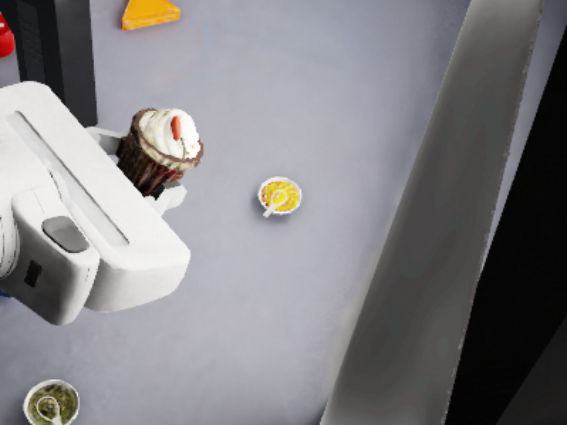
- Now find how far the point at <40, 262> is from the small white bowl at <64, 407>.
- 200 millimetres
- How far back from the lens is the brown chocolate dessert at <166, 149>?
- 824 millimetres
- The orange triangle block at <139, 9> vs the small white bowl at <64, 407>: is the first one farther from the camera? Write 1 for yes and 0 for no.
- 1
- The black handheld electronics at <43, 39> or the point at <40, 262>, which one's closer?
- The point at <40, 262>
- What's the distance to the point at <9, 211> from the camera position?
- 727 millimetres
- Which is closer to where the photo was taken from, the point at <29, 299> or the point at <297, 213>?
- The point at <29, 299>
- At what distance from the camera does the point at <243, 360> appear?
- 947 millimetres
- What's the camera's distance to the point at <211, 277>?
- 986 millimetres
